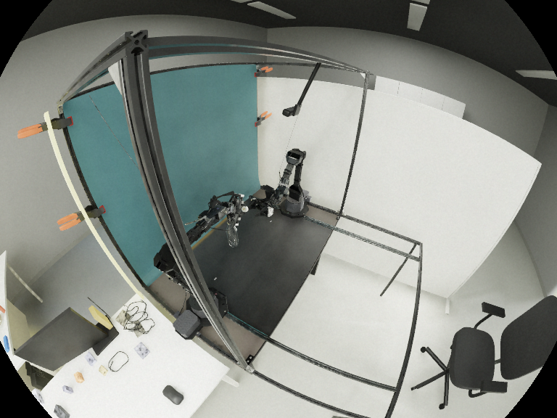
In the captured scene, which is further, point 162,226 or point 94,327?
point 94,327

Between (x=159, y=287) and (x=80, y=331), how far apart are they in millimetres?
528

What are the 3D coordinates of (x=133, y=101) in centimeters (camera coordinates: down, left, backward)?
(-8.0, 10.9, -11.9)

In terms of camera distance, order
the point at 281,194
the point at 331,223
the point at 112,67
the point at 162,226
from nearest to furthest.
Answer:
the point at 112,67 → the point at 162,226 → the point at 281,194 → the point at 331,223

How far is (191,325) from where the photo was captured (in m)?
0.784

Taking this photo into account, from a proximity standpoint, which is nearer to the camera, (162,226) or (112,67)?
(112,67)

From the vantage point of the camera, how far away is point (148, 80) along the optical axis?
0.399 feet

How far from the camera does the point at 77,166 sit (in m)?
0.537

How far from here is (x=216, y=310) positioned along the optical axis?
0.337m

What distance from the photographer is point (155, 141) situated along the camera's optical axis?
5.98 inches

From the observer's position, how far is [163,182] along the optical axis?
17.5 centimetres

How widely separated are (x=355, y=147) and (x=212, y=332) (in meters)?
1.280

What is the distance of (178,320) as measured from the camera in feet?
2.606

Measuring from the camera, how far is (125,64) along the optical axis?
9.9cm

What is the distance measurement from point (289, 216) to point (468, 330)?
65.14 inches

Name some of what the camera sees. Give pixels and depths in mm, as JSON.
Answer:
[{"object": "computer mouse", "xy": [172, 397], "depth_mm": 547}, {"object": "monitor", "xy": [81, 336], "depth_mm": 559}]

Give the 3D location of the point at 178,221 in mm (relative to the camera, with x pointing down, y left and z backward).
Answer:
(13, 106, -206)

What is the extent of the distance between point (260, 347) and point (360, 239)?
93.0 cm
